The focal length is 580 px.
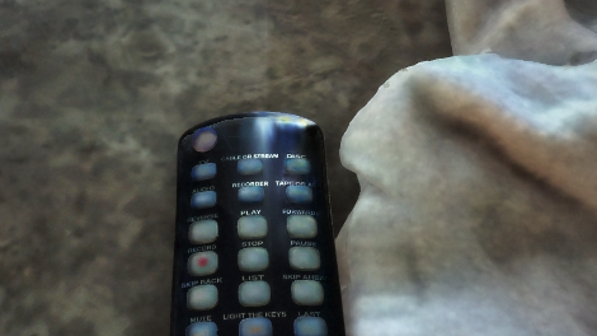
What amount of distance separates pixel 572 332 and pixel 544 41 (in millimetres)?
93

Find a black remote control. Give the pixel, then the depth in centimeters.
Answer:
(230, 189), 17.4 centimeters

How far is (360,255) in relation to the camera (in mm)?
174

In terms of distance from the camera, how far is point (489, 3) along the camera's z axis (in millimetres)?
220

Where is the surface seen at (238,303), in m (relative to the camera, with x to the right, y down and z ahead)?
(-0.017, 0.037, 0.157)

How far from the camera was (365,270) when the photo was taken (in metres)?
0.171

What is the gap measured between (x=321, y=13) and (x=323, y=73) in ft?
0.096

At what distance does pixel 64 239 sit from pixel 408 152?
0.376 ft

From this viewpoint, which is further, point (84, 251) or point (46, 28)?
point (46, 28)

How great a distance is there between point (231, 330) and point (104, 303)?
5.0 cm

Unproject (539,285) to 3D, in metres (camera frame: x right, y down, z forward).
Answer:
(0.066, 0.032, 0.167)

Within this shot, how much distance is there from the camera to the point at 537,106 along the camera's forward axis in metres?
0.175

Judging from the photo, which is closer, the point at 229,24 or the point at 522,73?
the point at 522,73

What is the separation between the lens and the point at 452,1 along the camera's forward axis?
0.223 metres

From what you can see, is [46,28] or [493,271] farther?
[46,28]

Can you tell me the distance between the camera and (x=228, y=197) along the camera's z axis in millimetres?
173

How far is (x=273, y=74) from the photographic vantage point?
8.66 inches

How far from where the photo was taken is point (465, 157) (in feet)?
0.580
